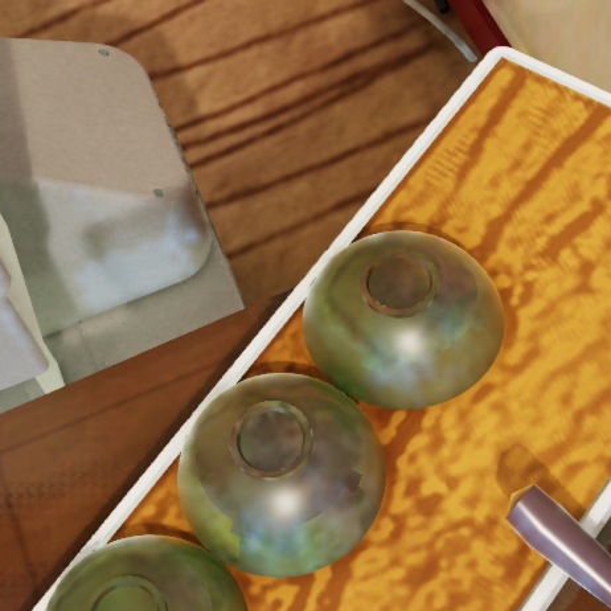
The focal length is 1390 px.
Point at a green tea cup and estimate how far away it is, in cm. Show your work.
Position in the image: (281, 451)
Opposite edges: (207, 549), (355, 402)
Apparent span = √((355 − 207)² + (549 − 402)²) = 209 px
True span ≈ 7.9 cm
Distance = focal length × true span ÷ apparent span = 1390 × 7.9 ÷ 209 = 52.5 cm
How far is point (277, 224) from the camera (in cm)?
165.7
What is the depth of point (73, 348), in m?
1.337
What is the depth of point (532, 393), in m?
0.535
